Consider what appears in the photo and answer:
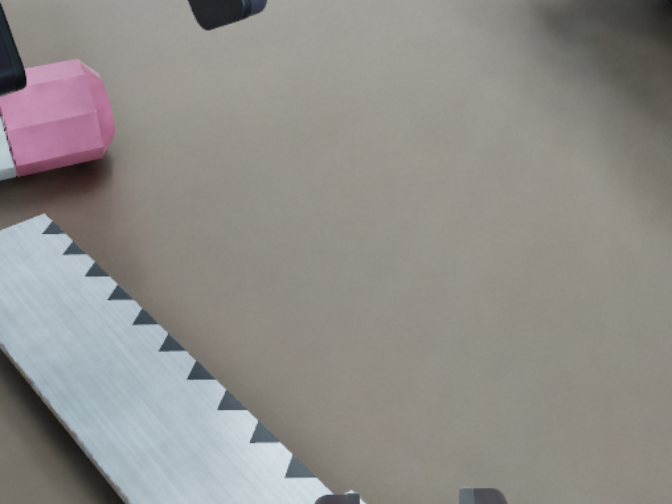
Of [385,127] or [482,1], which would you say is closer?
[385,127]

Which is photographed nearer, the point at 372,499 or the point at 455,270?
the point at 372,499

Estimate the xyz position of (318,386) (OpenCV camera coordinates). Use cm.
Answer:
(-0.4, 3.1, 23.3)

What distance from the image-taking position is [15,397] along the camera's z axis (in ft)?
0.771

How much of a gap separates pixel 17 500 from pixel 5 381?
37 mm

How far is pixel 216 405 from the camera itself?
8.35 inches

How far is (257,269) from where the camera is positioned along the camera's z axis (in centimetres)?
27.0

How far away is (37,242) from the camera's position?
26.4cm

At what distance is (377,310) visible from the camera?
25.5cm

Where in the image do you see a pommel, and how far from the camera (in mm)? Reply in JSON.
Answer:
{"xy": [76, 128], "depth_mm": 299}

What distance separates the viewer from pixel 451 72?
0.360 meters

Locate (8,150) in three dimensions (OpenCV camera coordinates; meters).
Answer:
(-0.092, -0.029, 0.296)

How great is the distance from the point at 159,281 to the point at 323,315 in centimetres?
4.5

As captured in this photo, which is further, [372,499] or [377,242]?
[377,242]

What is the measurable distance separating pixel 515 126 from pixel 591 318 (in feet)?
0.318

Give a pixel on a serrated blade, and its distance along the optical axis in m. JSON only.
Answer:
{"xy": [212, 494], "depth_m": 0.193}

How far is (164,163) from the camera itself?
1.035ft

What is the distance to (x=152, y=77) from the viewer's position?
0.363m

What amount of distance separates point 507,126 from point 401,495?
6.14 inches
